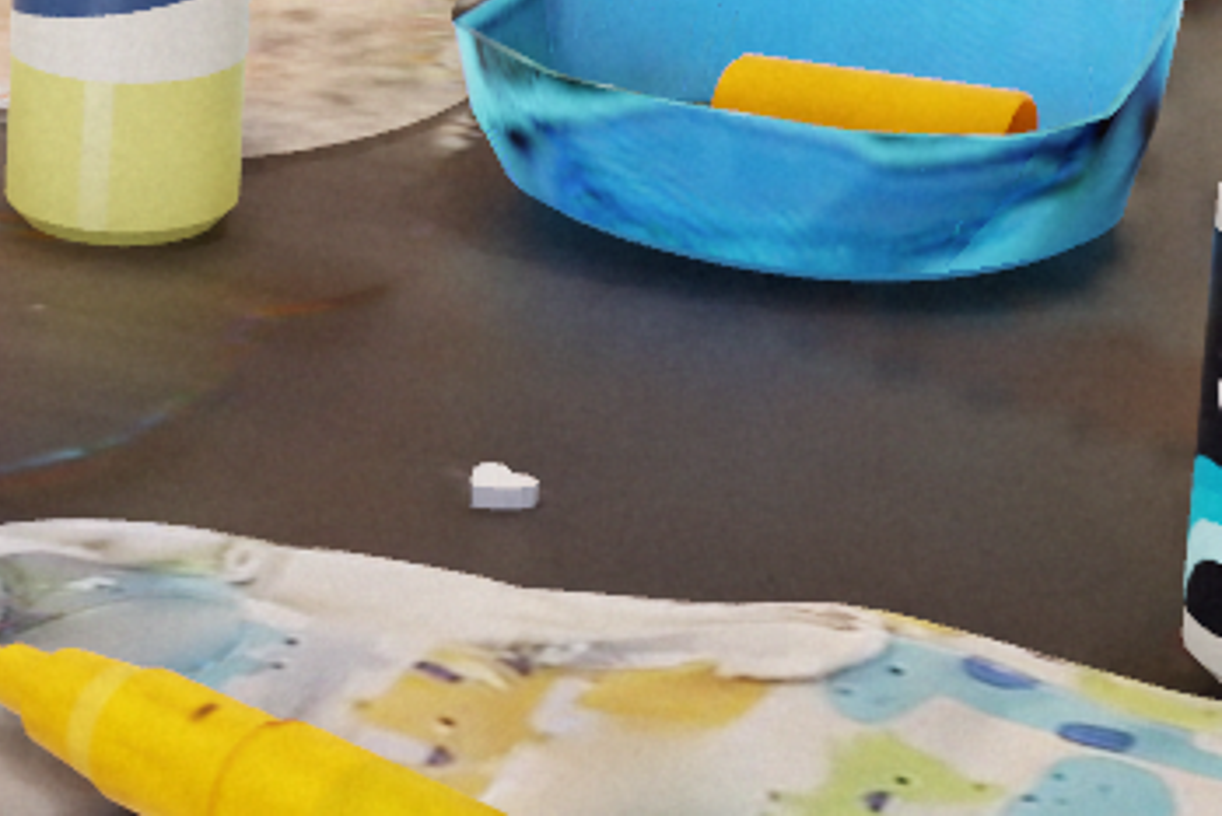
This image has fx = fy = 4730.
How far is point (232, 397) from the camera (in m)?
0.620
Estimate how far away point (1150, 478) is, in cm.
59.8
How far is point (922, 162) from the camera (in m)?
0.654
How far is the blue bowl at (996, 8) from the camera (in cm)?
68.1
